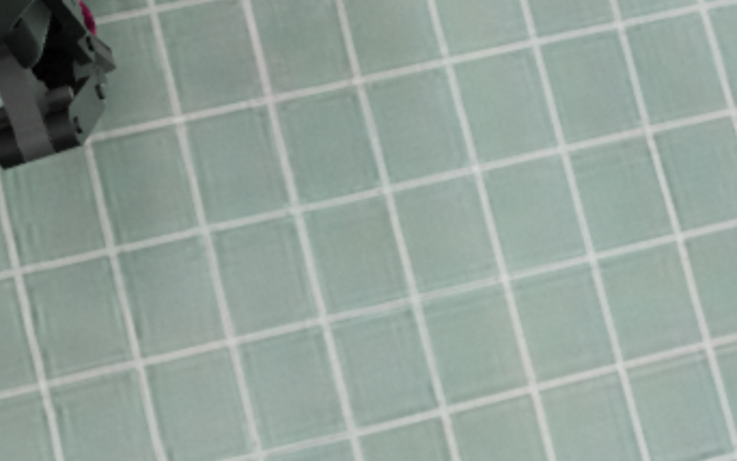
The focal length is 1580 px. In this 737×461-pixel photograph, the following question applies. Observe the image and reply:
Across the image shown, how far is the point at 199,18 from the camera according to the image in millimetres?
669

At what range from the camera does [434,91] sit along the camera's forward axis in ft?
2.216

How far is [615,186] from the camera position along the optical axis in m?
0.678

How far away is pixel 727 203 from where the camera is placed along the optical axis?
0.682m

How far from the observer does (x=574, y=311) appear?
26.19 inches

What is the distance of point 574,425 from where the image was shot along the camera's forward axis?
2.153 feet

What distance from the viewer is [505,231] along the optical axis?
0.668 m

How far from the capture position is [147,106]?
65.9 cm

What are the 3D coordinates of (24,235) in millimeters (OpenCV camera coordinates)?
(-140, 2, 643)

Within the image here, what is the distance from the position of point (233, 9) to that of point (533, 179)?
146mm

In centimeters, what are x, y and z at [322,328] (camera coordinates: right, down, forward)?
(-1.9, 4.0, 65.1)

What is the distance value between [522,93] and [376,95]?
63 millimetres

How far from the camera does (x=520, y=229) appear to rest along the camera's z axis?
66.9 cm

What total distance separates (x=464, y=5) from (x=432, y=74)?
0.112 ft

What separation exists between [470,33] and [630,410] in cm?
17.4

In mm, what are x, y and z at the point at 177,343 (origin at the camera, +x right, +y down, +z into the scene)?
(-78, 46, 642)
